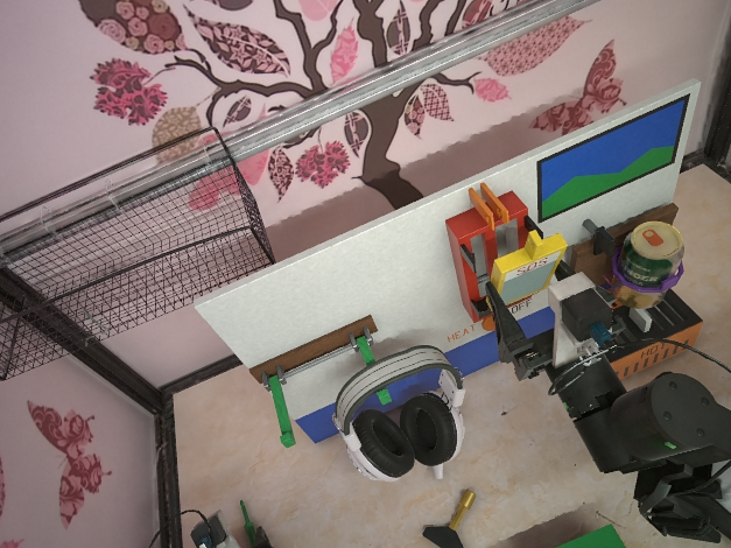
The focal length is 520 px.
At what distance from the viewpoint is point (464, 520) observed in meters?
0.724

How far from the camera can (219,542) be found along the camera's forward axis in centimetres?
63.6

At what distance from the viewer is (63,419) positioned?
775 millimetres

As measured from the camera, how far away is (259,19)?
24.81 inches

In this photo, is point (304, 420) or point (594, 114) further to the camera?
point (594, 114)

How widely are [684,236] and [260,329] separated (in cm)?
75.1

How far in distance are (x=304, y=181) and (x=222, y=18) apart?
0.886 feet

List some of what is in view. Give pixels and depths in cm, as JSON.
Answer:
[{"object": "black wire basket", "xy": [161, 149], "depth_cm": 66.0}, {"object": "drink container", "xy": [659, 252], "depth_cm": 61.4}]

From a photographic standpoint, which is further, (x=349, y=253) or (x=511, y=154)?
(x=511, y=154)

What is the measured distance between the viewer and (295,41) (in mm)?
664

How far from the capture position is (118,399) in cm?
94.0

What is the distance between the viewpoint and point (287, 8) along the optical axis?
0.632m

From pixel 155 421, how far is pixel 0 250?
1.535 feet

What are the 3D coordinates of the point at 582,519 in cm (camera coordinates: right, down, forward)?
(28.4, 32.1, 68.8)

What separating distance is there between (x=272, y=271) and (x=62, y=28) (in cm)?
35.1

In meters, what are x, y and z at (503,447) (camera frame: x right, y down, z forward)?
(0.202, 0.254, 0.771)

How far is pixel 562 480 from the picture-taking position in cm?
72.2

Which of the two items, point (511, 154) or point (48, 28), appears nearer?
point (48, 28)
